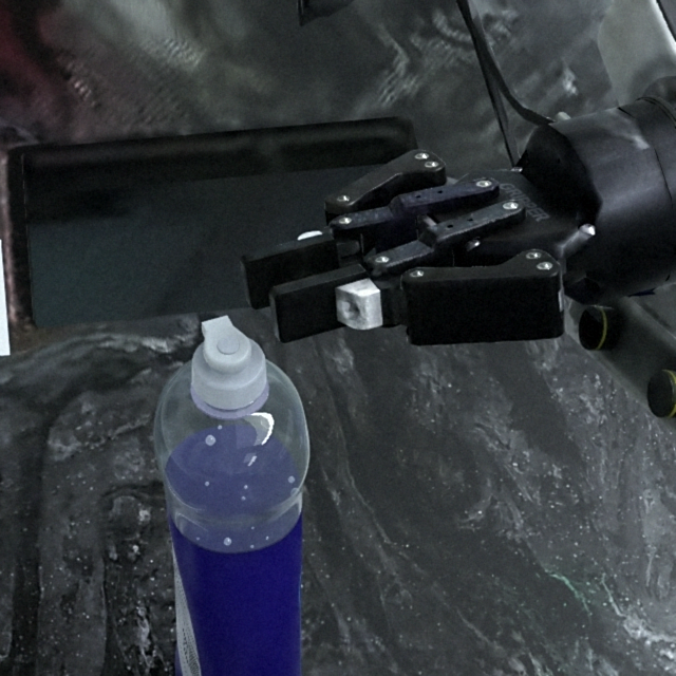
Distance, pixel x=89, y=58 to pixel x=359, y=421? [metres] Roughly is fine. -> 0.3
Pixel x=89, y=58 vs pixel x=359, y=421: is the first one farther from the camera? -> Yep.
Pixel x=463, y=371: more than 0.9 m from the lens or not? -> Yep.
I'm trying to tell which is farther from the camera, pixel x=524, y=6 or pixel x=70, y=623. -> pixel x=524, y=6
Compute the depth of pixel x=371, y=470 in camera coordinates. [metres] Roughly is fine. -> 1.2
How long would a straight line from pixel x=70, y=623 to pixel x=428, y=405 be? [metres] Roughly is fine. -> 0.2
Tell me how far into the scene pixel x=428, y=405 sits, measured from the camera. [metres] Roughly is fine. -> 1.2
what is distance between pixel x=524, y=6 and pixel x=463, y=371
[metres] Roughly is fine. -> 0.3
